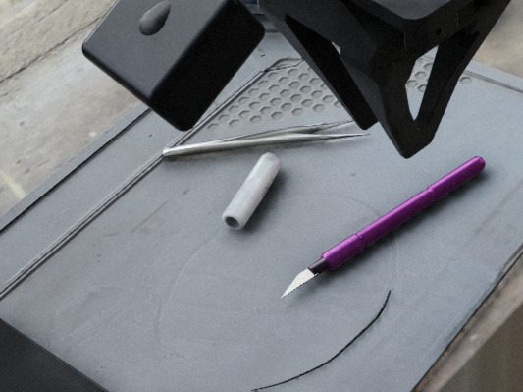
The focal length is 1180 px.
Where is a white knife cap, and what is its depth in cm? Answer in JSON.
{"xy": [239, 207], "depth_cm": 54.6}
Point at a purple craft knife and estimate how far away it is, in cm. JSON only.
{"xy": [404, 210], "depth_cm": 53.6}
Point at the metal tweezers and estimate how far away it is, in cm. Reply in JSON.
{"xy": [287, 139], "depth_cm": 58.6}
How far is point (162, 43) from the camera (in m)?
0.350
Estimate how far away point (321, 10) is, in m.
0.399
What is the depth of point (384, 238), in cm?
53.6
